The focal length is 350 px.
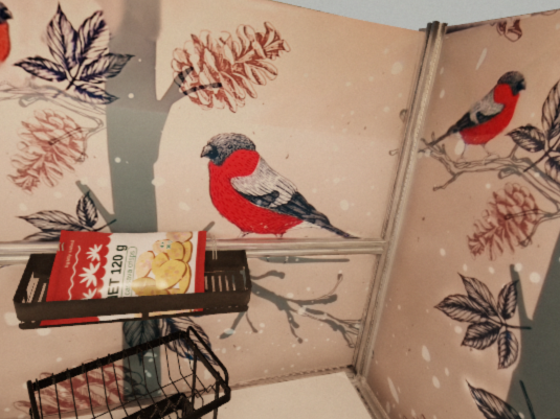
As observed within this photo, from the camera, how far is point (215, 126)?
2.481 ft

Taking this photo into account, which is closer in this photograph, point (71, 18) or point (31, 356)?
point (71, 18)

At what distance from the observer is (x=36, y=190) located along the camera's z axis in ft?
2.30

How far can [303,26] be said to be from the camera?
723 mm

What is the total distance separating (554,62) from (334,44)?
1.345 feet

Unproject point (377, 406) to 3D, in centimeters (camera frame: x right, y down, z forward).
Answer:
(27.6, 55.5, 95.9)

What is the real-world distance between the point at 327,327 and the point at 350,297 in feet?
0.37

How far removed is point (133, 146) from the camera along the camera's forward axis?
725 mm

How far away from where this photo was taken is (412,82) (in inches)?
32.18

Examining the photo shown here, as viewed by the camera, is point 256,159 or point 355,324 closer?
point 256,159

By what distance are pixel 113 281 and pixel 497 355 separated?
70.6cm

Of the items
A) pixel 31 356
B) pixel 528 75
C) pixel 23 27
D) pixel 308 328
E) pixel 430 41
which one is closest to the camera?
pixel 528 75

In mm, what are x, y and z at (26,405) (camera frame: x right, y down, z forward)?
(-566, 444, 830)

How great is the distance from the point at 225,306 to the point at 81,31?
56.6cm

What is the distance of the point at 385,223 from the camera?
0.92m

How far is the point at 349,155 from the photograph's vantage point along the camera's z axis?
0.84 m

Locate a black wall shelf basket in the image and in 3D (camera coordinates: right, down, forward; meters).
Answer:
(204, 302), at (-0.143, 0.181, 0.690)

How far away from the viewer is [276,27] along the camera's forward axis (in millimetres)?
714
